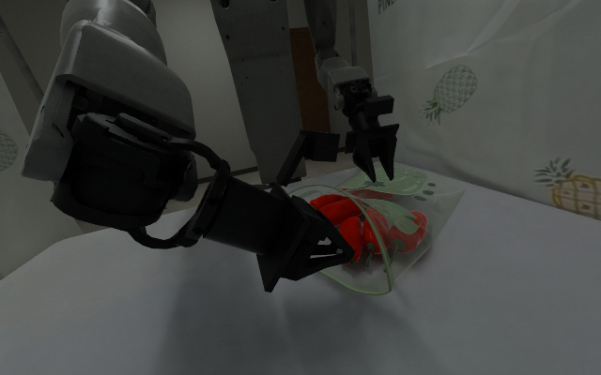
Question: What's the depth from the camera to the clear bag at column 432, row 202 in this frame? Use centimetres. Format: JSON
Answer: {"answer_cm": 34.5}

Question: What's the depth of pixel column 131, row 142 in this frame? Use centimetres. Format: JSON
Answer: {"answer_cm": 12.3}

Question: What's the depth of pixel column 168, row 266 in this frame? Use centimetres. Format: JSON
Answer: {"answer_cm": 36.8}

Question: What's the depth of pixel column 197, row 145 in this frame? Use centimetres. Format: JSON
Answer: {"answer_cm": 14.8}

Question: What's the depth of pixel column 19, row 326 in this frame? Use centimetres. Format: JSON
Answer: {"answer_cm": 29.4}

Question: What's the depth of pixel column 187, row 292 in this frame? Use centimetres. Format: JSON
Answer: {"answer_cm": 30.5}

